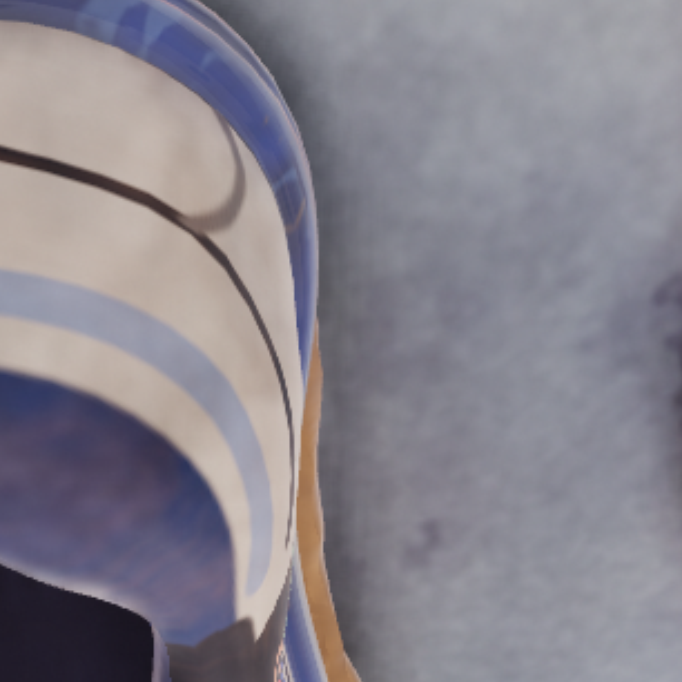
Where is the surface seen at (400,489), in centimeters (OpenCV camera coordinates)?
(0.8, 2.0, 18.0)

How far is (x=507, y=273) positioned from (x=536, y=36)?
2.8 cm

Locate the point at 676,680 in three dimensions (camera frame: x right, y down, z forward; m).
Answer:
(0.050, 0.051, 0.204)

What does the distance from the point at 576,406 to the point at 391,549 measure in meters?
0.03

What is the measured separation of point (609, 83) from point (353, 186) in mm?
30

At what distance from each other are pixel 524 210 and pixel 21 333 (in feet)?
0.29

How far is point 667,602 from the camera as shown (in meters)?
0.20

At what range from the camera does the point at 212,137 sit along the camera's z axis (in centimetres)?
11.8

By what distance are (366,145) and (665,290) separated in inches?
1.66

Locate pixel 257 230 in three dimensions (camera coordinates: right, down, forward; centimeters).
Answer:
(-0.7, -0.9, 11.7)

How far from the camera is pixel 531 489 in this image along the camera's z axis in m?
0.18

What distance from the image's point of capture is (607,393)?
0.18 metres

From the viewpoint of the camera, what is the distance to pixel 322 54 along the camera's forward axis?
0.15 m

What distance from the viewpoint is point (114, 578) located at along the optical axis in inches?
3.45

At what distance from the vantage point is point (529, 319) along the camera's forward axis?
170 millimetres

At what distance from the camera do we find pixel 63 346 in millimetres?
86

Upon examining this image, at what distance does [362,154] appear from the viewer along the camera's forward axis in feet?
0.51
